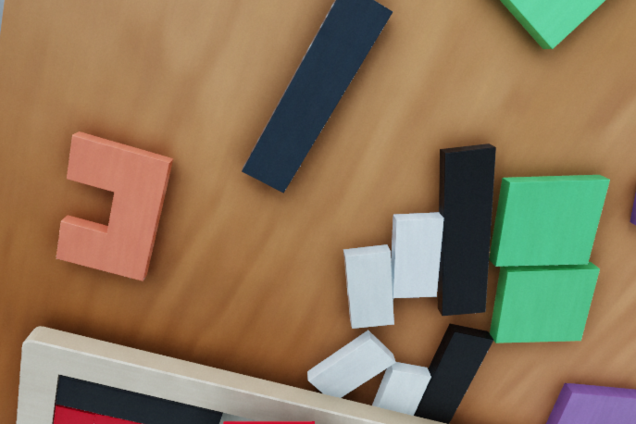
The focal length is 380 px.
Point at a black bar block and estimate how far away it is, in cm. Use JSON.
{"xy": [329, 81], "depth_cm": 10.6}
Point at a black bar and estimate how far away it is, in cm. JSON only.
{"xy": [462, 226], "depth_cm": 12.0}
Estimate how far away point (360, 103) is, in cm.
11.3
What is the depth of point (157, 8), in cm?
10.6
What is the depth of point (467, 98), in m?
0.11
